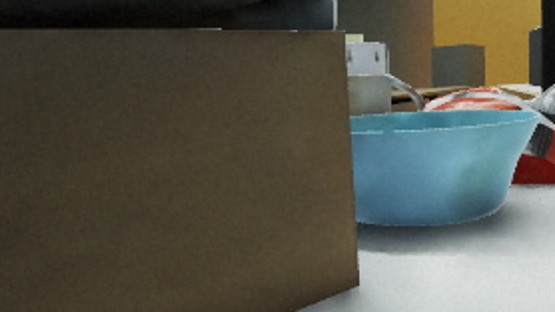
How far do you reckon the blue bowl at (x=472, y=151) is from point (x=198, y=35)?

7.9 inches

How far do you reckon point (x=320, y=165) is from point (x=274, y=229)?

1.4 inches

How far do you reckon point (x=94, y=197) is from point (x=178, y=35)?

2.5 inches

How far do you reckon point (x=118, y=65) is from point (x=46, y=69)?

0.9 inches

Would you say the blue bowl at (x=472, y=151) or point (x=178, y=35) is farther from the camera?

the blue bowl at (x=472, y=151)

Point (x=320, y=165) vs point (x=118, y=65): is the first one nearer the camera? Write 1 for yes and 0 for no.

0

